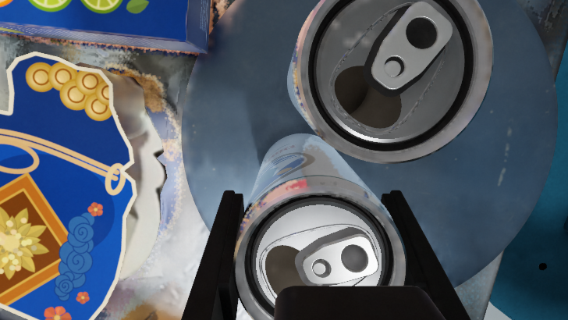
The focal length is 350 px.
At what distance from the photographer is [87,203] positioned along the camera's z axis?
187mm

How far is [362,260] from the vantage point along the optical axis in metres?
0.105

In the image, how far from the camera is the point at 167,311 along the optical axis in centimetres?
25.8

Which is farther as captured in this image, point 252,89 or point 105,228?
point 252,89

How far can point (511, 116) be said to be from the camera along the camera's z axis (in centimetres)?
22.6

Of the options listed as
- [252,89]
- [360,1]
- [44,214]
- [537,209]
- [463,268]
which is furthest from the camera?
[537,209]

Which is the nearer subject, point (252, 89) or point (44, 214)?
point (44, 214)

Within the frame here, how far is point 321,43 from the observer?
93mm

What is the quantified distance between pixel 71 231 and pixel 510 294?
64.2cm

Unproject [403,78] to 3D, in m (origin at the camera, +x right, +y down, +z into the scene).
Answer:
(0.032, -0.022, 0.093)

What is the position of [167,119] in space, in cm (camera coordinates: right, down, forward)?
(-7.7, -2.7, 23.0)

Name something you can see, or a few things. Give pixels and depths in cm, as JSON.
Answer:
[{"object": "silver can", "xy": [436, 48], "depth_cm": 9.0}]

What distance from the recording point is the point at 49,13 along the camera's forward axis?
171mm

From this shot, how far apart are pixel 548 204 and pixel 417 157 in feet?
1.911

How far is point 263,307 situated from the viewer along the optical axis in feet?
0.356

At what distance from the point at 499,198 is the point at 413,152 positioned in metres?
0.182

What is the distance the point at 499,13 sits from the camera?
0.214 m

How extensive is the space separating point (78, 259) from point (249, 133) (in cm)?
12.1
